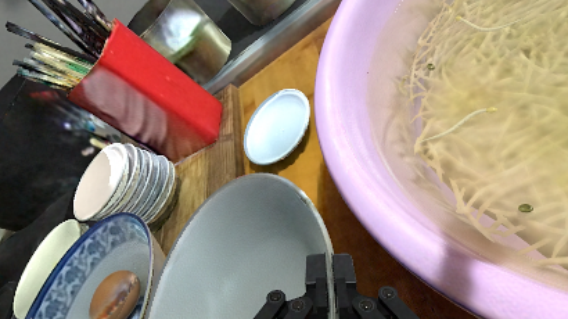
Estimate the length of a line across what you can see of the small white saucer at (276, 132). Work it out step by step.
Real size ≈ 9.6 cm
Edge pixels: (258, 164), (295, 90)
Size in pixels = √((295 − 258)² + (164 − 90)²) = 83 px
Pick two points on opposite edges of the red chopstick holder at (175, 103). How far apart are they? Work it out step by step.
Real size ≈ 16.4 cm
Edge pixels: (97, 62), (215, 141)
Size in pixels = √((215 − 97)² + (141 − 62)²) = 142 px
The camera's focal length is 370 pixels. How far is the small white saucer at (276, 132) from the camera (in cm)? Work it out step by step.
Depth = focal length × real size ÷ size in pixels = 370 × 9.6 ÷ 83 = 42.8 cm
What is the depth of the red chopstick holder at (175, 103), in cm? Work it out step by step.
Depth = focal length × real size ÷ size in pixels = 370 × 16.4 ÷ 142 = 42.7 cm
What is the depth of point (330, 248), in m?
0.17
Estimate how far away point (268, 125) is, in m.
0.45
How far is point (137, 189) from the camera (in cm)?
41.9
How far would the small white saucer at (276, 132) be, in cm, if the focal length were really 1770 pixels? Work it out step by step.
Depth = focal length × real size ÷ size in pixels = 1770 × 9.6 ÷ 83 = 204.7 cm
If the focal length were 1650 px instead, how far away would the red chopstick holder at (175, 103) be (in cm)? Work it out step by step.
Depth = focal length × real size ÷ size in pixels = 1650 × 16.4 ÷ 142 = 190.6 cm
